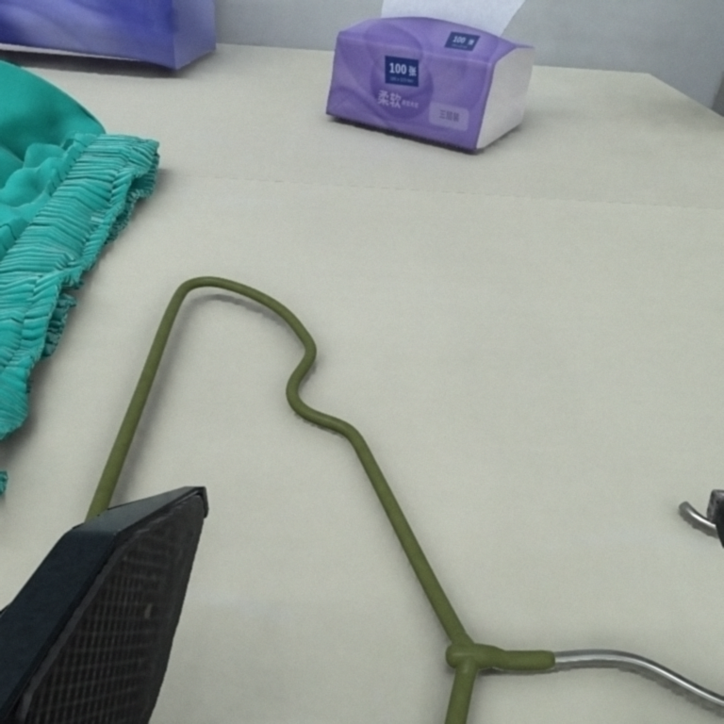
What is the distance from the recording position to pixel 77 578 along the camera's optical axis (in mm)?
69

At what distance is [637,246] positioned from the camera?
31.2 centimetres

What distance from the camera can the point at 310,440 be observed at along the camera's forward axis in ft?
0.607

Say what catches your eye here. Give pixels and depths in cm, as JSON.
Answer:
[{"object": "olive hanger", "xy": [462, 656], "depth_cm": 12.7}, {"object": "small purple tissue pack", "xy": [448, 87], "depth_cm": 40.4}]

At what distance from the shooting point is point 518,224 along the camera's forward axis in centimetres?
32.5

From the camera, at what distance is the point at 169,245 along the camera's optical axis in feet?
0.921

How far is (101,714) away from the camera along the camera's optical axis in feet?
0.229

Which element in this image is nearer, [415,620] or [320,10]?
[415,620]

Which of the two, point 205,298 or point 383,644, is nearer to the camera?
point 383,644

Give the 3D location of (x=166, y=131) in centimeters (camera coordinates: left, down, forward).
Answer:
(13.0, -15.4, 41.3)

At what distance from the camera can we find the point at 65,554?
0.239 feet

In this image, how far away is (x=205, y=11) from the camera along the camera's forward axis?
58.5 cm

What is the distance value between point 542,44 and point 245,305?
23.32 inches

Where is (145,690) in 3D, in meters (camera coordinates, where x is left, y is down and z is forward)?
(0.029, 0.043, 0.082)

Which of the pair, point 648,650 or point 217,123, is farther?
point 217,123

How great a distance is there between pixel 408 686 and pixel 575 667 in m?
0.037

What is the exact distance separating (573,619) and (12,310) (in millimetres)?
194

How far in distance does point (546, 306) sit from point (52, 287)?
189mm
